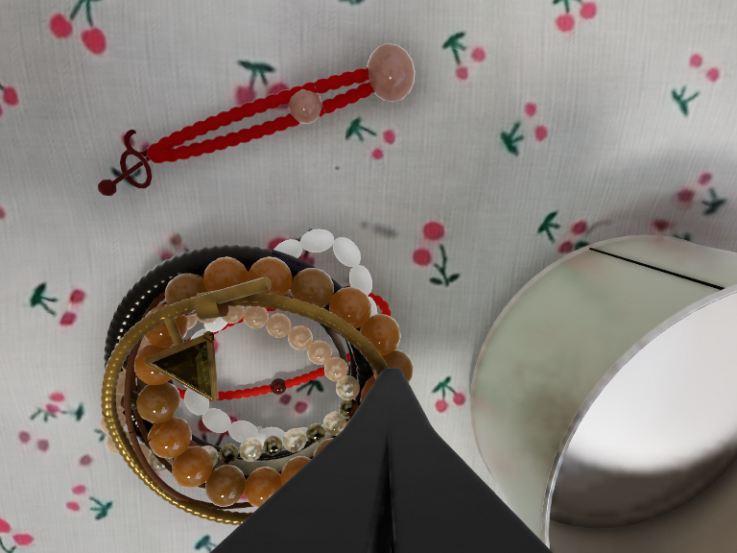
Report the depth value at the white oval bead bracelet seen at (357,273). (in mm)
Somewhere near 135 mm.
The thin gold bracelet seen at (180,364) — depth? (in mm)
That's 111 mm.
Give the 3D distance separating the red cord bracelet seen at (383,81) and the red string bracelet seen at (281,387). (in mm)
I get 94 mm.
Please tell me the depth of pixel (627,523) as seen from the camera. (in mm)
159 mm or so.
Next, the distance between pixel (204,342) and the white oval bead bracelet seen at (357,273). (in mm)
Estimated: 45 mm.
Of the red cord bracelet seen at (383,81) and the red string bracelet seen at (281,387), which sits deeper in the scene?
The red string bracelet is further.
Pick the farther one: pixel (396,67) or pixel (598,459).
Pixel (598,459) is the more distant one.
